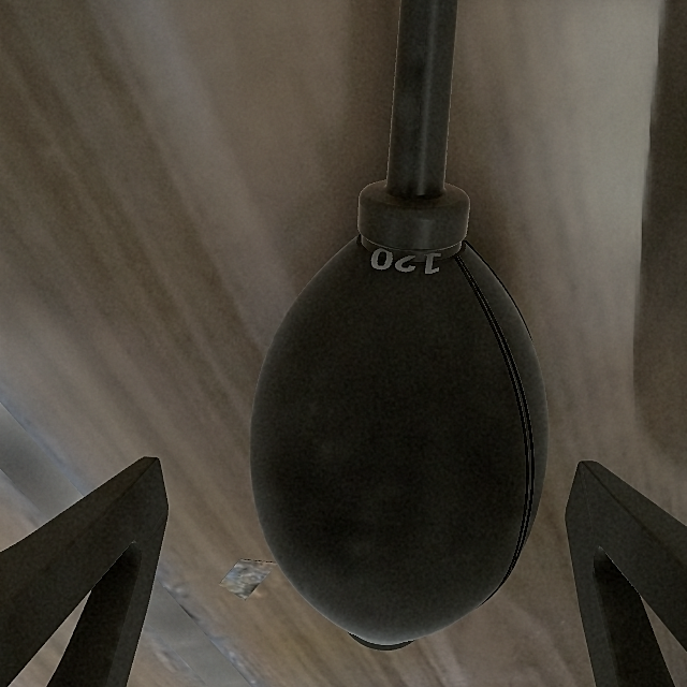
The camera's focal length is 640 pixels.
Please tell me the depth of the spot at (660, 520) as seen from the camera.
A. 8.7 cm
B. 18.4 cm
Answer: A. 8.7 cm
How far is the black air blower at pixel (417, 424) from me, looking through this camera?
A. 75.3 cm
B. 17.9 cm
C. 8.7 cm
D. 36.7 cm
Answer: C. 8.7 cm
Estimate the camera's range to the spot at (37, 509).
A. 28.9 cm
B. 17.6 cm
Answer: B. 17.6 cm
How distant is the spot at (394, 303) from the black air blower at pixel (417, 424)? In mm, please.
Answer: 17 mm
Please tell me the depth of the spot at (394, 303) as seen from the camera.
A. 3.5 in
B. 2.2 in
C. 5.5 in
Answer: A. 3.5 in
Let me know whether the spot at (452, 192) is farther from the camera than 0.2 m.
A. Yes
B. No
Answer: B. No
